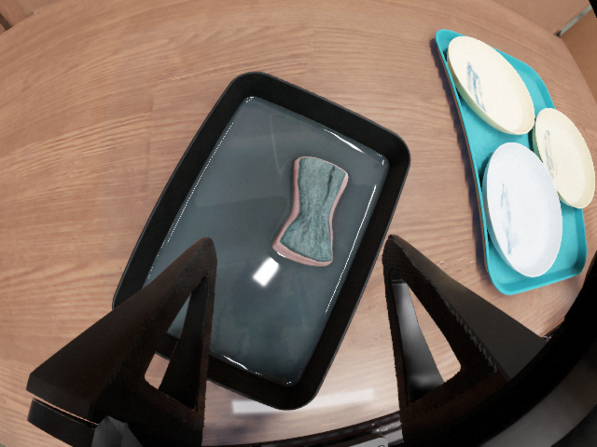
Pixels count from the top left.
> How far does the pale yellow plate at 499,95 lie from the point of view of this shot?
Roughly 32.8 centimetres.
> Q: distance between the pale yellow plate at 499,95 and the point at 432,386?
45.2 centimetres or so.
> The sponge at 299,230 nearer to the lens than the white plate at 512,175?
yes
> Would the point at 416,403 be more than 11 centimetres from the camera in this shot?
no
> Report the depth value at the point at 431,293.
6.8 centimetres, roughly.
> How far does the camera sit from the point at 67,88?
I'd estimate 25.5 centimetres.
